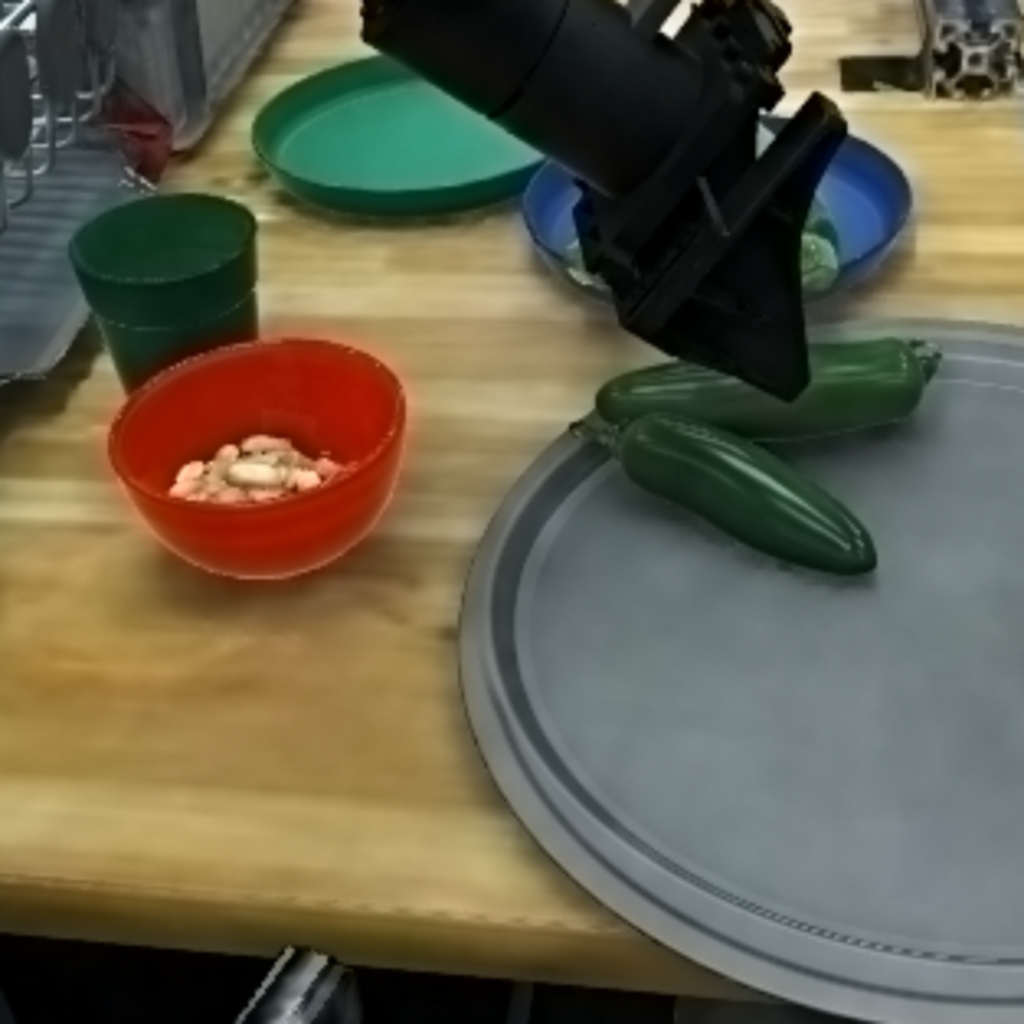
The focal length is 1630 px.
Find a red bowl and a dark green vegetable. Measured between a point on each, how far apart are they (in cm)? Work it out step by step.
Red bowl: at (335, 423), depth ≈ 64.8 cm
Dark green vegetable: at (688, 459), depth ≈ 60.0 cm
Offset in the image plane ≈ 13.6 cm
Depth offset = 64.8 - 60.0 = 4.8 cm
Total distance = √(offset in the image plane² + depth offset²) = √(13.6² + 4.8²) = 14.4 cm
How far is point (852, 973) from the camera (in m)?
0.440
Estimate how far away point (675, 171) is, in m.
0.546
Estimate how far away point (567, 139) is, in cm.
54.8
